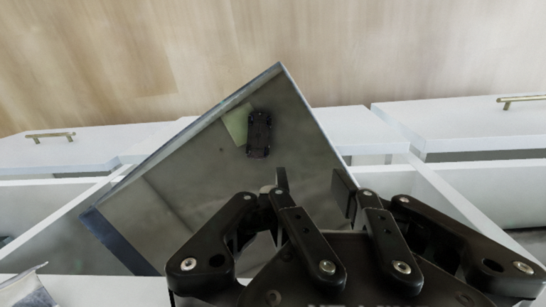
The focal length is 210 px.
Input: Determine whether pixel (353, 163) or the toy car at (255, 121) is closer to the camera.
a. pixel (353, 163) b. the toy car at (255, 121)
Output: b. the toy car at (255, 121)
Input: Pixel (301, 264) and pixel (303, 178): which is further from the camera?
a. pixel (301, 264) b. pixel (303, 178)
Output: b. pixel (303, 178)
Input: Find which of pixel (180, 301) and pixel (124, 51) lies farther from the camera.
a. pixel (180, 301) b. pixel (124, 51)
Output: b. pixel (124, 51)
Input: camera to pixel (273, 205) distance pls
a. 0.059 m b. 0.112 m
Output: b. 0.112 m
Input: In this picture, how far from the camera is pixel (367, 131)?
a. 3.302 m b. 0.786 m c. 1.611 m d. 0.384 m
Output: d. 0.384 m
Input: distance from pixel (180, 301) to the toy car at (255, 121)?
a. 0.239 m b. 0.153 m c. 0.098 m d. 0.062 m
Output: a. 0.239 m
